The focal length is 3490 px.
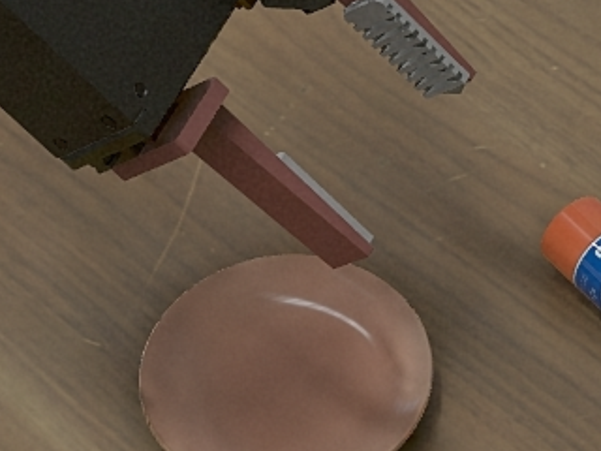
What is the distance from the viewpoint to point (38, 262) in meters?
1.219

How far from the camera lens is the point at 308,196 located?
1048mm

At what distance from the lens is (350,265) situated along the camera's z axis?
1.190 metres

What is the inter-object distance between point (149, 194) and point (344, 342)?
0.099m

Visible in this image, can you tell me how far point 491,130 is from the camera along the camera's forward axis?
1238 millimetres

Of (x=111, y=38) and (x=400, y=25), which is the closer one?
(x=111, y=38)

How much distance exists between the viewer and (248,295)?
1.194 metres

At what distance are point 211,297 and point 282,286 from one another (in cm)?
2.5

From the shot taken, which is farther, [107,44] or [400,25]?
[400,25]

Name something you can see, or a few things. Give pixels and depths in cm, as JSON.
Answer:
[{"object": "pink disc", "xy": [243, 354], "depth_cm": 118.4}]

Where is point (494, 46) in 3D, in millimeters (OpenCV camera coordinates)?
(70, -65, 1263)

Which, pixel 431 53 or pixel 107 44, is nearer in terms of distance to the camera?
pixel 107 44

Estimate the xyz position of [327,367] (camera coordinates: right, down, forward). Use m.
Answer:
(0.009, 0.048, 1.178)

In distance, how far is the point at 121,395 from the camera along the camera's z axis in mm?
1181

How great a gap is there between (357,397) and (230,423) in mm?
44

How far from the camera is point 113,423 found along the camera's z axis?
117.4cm

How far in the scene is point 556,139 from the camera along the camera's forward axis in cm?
123.3

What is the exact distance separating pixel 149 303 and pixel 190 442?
6.5cm
